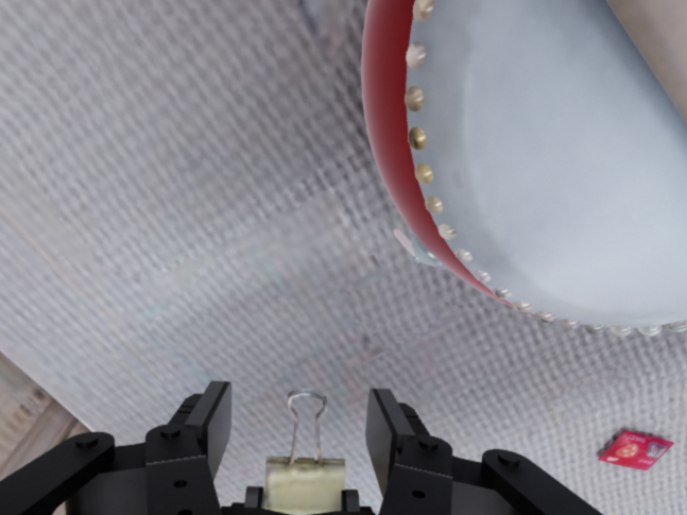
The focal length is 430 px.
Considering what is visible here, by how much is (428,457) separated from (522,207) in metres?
0.101

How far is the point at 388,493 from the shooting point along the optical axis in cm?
7.8

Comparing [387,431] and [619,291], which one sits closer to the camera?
[387,431]

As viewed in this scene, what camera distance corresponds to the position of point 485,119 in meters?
0.152

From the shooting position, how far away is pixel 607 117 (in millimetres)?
156

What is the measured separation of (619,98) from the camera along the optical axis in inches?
6.07

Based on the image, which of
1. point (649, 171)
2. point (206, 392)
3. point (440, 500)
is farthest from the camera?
point (649, 171)

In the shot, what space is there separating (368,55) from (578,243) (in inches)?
4.35

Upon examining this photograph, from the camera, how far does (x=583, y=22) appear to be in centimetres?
14.4

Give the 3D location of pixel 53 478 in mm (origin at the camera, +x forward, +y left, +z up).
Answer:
(79, 60, -46)

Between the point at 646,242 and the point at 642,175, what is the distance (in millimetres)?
27

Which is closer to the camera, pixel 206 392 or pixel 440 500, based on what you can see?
pixel 440 500

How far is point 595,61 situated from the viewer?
0.488 ft

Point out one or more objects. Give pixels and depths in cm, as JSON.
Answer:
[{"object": "small red packet", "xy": [629, 452], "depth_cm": 40.0}, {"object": "yellow binder clip", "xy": [289, 490], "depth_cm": 15.9}]

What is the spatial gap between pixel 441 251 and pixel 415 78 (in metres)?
0.075

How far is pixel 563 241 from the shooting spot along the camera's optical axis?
0.172 meters

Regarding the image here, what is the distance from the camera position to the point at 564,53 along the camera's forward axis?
14.7cm

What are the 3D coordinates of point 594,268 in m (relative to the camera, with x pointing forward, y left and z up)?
(0.179, -0.096, -0.006)
